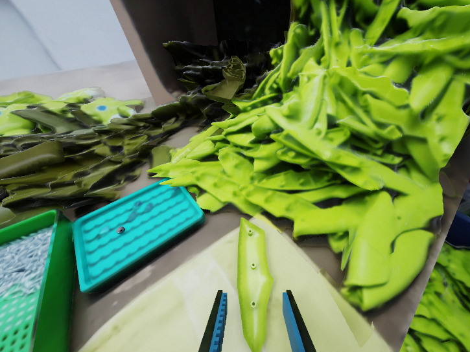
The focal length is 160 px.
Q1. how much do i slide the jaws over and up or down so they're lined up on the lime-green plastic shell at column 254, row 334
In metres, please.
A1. 0.000 m right; 0.038 m down.

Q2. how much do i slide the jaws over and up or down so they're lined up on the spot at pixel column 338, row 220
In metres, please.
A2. 0.107 m right; 0.040 m up.

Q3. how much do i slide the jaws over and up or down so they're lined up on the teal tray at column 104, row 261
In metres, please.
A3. 0.159 m left; 0.004 m up.

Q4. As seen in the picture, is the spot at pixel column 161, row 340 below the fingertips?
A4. Yes.

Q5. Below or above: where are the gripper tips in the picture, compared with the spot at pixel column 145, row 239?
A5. Below.

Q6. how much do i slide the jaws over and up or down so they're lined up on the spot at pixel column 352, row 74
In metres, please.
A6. 0.140 m right; 0.235 m up.

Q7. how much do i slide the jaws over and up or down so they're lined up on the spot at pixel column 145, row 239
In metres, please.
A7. 0.124 m left; 0.021 m up.

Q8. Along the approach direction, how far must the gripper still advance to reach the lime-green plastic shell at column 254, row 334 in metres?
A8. 0.009 m.

